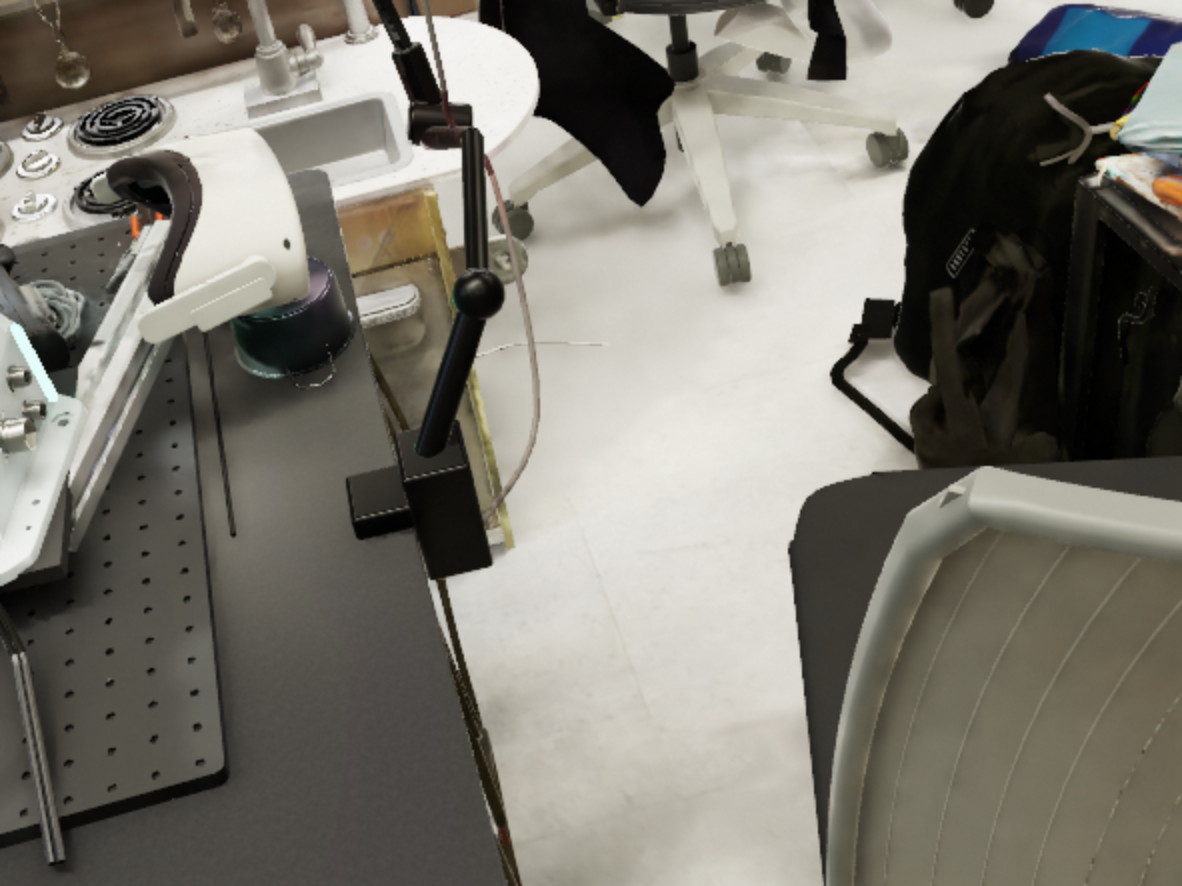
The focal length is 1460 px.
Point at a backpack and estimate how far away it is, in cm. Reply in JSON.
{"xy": [1009, 353], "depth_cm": 167.7}
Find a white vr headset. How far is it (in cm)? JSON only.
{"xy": [225, 221], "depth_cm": 99.4}
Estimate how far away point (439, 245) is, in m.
1.584
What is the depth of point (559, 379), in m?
2.119
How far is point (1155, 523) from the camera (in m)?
0.460
